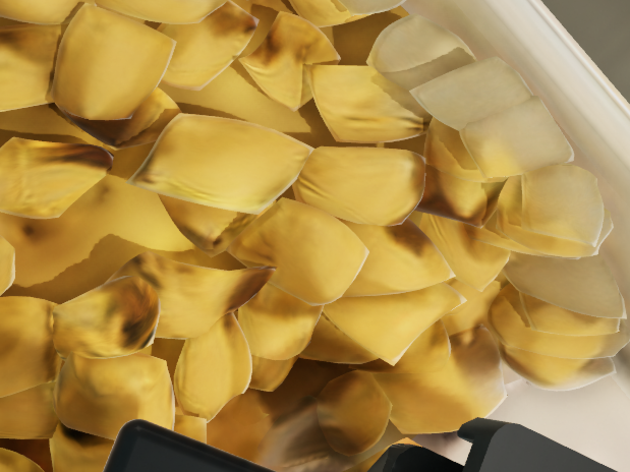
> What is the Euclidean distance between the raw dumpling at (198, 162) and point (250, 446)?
That's roughly 8.5 cm.
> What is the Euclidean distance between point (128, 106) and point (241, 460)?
That's roughly 13.1 cm.
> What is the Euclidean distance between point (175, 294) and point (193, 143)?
That's roughly 3.5 cm.
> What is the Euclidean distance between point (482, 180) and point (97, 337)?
That's roughly 9.8 cm.
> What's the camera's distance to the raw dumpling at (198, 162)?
Somewhere near 51.4 cm.
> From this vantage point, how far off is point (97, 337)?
50.3 cm, roughly.
